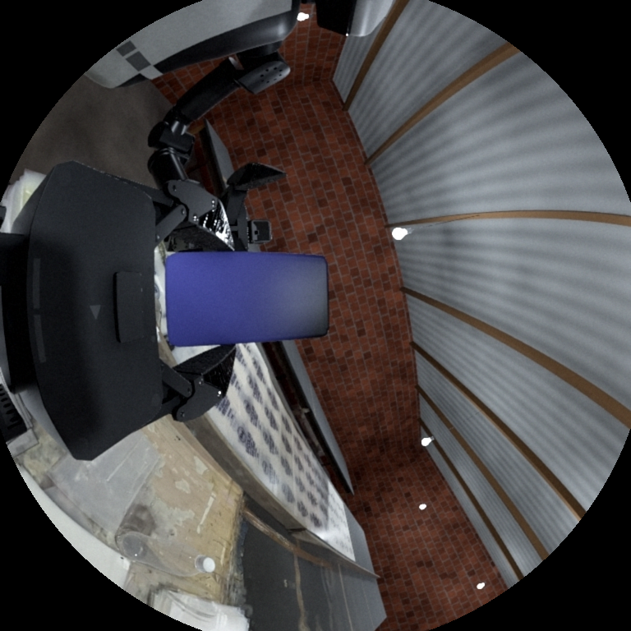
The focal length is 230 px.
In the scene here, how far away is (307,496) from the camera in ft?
4.366

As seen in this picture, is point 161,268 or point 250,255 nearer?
point 250,255

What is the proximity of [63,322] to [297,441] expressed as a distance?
1.987 m

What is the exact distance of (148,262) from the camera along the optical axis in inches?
2.49

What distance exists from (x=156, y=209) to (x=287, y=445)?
65.27 inches

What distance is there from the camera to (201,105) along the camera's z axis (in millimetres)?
330

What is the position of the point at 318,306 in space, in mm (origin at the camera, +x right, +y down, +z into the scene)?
(3, -8, 220)

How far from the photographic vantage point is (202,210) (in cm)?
11.4

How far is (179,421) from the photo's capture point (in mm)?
93

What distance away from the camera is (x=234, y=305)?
18.0 centimetres

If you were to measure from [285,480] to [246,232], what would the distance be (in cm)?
134.5

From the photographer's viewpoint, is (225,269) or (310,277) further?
(310,277)

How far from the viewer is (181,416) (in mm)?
95

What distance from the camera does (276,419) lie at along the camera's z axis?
1.418 meters

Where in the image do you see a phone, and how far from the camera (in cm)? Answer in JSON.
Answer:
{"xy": [218, 282], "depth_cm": 17.2}

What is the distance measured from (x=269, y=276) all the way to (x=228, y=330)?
58 millimetres

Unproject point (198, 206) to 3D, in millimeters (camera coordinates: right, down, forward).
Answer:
(-67, -62, 110)

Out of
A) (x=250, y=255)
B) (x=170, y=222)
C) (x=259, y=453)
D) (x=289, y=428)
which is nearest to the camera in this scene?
(x=170, y=222)
